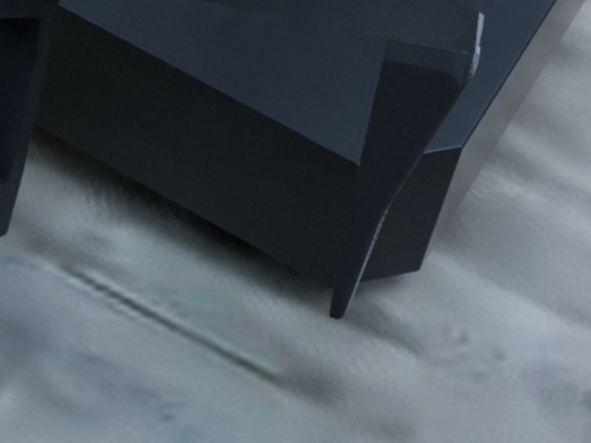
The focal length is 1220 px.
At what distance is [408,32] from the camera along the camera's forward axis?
272mm

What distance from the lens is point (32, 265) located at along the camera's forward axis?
1.164 metres

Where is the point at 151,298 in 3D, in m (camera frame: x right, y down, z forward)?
(-0.136, 0.072, 1.157)

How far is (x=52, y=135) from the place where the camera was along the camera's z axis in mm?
1241

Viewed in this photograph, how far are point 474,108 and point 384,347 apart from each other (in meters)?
0.273

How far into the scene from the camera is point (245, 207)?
1.098m

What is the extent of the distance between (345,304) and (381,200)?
3.3 centimetres

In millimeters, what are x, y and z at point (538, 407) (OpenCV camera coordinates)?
(227, 174, 1132)

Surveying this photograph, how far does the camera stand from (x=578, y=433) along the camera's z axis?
1.122 metres

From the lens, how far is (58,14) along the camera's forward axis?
1.015 meters

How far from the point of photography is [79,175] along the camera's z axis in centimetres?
121.9

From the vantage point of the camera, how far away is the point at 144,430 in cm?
108.9

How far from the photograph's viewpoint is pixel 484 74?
3.299ft

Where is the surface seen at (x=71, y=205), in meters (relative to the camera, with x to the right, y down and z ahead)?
(-0.219, -0.016, 1.201)

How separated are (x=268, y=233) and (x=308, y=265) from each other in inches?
1.86

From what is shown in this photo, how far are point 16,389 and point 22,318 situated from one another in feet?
0.231
